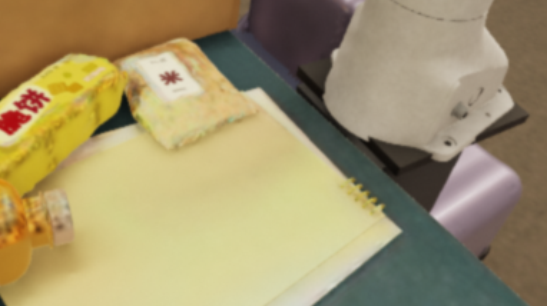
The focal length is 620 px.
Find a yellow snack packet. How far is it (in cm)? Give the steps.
Location: (7, 143)
Edges: (7, 95), (57, 164)
Size in pixels = sqrt((57 - 7)**2 + (164 - 95)**2) = 85 px
Real size ~ 6.8 cm
Depth = focal length * real size / size in pixels = 620 * 6.8 / 85 = 49.6 cm
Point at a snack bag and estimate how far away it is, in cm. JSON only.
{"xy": [162, 97], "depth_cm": 58.0}
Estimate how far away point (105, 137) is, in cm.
56.0
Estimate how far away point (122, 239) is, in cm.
48.3
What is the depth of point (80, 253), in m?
0.467
